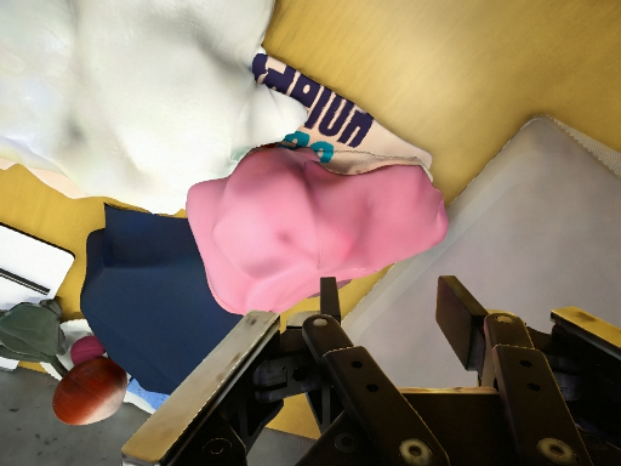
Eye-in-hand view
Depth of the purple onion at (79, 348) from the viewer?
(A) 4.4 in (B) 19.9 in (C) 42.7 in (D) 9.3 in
B
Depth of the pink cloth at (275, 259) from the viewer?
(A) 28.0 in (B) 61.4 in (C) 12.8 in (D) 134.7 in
C
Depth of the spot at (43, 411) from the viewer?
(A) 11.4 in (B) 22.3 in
B
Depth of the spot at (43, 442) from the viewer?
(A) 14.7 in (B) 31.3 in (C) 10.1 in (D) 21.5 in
D
